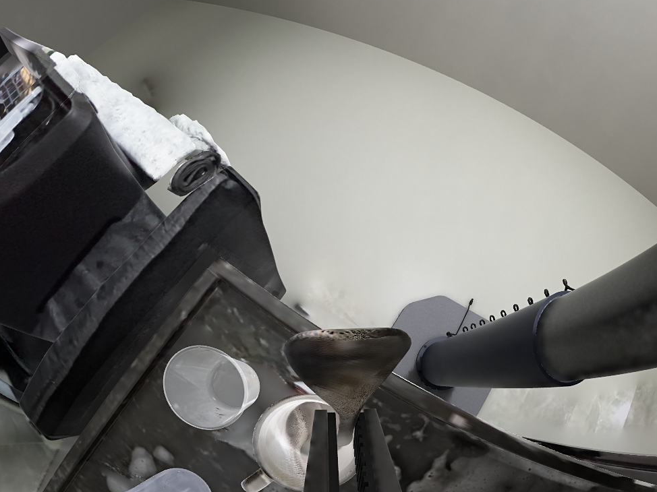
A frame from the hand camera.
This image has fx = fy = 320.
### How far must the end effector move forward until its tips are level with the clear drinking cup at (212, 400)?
16.1 cm.

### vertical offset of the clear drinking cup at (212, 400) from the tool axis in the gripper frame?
14.5 cm down.

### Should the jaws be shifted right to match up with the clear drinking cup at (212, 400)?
No.

